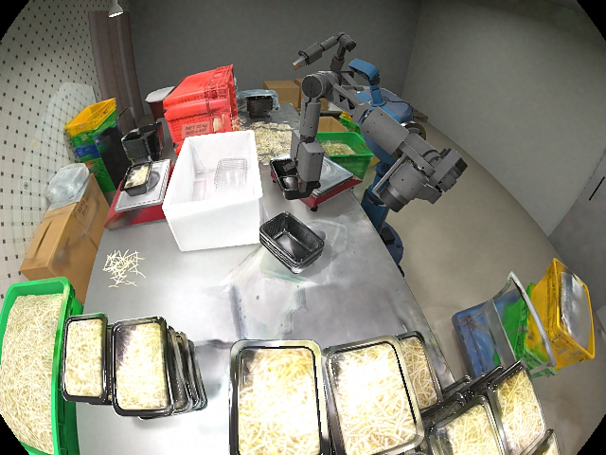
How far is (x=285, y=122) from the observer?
5.076 ft

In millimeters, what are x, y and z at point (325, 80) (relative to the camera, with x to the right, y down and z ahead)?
(50, -333, 484)

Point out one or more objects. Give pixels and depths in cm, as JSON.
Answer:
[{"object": "white box", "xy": [219, 222], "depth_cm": 71.4}]

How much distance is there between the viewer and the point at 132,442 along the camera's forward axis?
33.7cm

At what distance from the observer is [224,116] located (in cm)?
99.0

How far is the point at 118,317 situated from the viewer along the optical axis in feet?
1.883

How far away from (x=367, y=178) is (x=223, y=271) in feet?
6.943

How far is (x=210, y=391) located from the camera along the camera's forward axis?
48.7 centimetres

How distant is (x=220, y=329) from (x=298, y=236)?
37.4 centimetres

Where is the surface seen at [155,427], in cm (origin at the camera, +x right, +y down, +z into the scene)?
(-36.8, 50.0, 38.6)

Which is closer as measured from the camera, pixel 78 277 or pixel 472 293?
pixel 78 277

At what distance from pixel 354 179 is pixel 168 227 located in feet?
2.547

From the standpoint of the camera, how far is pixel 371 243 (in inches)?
34.16

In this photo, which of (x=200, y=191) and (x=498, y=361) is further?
(x=498, y=361)

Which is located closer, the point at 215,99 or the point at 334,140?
the point at 215,99

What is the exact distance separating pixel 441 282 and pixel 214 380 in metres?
1.745

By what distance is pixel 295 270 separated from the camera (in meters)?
0.688

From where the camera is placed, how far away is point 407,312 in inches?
26.83
